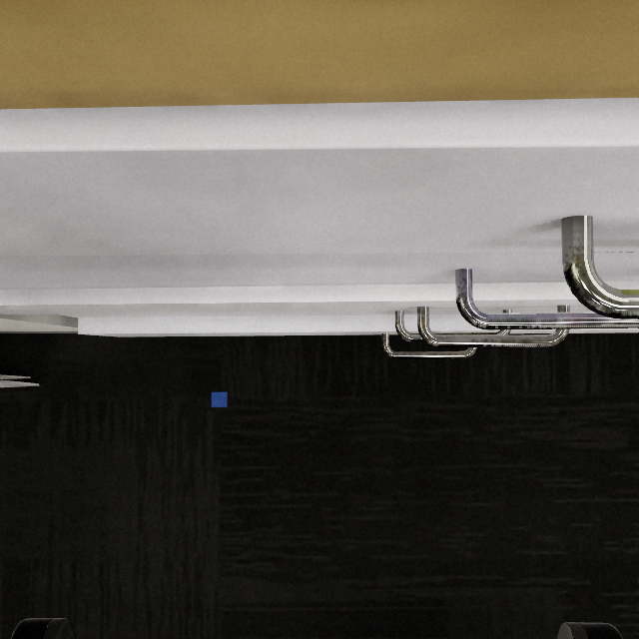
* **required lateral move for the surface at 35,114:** left
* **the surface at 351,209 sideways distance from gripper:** right: 9 mm
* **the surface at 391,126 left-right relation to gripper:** right
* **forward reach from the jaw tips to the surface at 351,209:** 90 mm
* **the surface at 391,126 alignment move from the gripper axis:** right: 14 mm / up: 70 mm
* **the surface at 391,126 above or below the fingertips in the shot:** above
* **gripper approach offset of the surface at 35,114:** 48 mm
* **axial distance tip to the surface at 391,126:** 47 mm
